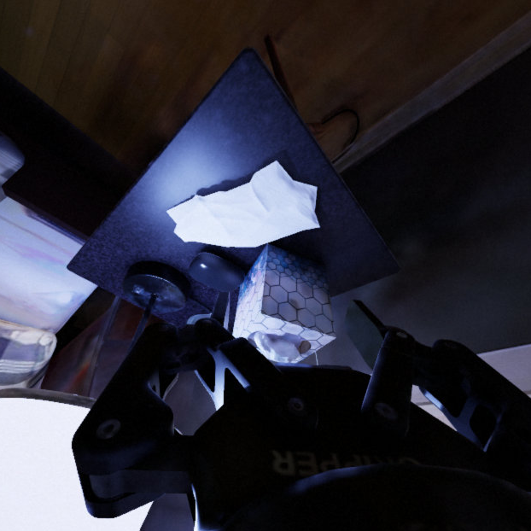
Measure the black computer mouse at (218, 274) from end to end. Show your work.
Actual size ≈ 8.8 cm
Opposite edges: (193, 261), (240, 285)
Apparent size = sqrt((240 - 193)^2 + (285 - 261)^2) = 53 px
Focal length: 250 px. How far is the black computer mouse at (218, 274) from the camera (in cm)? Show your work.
Depth = focal length * actual size / apparent size = 250 * 8.8 / 53 = 41.5 cm
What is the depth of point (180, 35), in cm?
71.3
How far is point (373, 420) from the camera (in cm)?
6.9
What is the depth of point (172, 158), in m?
0.302
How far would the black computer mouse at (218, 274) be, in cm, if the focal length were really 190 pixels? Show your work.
Depth = focal length * actual size / apparent size = 190 * 8.8 / 53 = 31.5 cm
